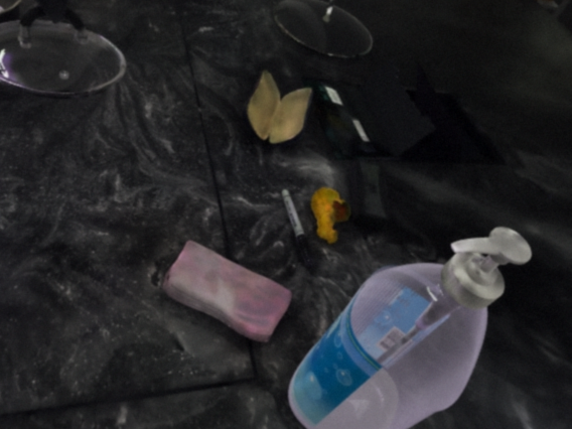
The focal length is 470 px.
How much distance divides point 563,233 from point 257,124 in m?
0.58

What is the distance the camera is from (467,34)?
51.31 inches

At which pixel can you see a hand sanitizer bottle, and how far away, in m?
(366, 367), 0.366 m

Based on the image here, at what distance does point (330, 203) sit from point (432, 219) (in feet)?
0.66

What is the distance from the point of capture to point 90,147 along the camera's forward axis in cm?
64.8

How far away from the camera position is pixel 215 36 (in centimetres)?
92.4

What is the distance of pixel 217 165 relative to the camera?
69.8 centimetres

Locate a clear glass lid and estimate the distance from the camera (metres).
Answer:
[68, 60], 0.540 metres

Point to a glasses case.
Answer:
[290,122]

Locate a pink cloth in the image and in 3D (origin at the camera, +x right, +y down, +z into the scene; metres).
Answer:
[225,298], at (-0.070, 0.096, 0.532)

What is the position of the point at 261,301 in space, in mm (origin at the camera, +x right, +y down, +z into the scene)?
(-29, 101, 539)

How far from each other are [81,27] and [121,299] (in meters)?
0.33

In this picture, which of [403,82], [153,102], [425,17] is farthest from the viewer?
[425,17]

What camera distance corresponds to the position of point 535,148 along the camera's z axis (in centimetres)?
101.0

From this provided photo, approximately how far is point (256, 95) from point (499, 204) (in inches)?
18.62

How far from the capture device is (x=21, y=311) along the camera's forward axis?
1.570 feet

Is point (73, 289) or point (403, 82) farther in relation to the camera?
point (403, 82)

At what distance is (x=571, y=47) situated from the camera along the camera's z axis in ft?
4.84

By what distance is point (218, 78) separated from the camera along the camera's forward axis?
0.84 meters

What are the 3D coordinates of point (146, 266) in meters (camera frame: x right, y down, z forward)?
(-0.168, 0.062, 0.556)

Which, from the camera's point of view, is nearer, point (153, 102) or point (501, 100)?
point (153, 102)
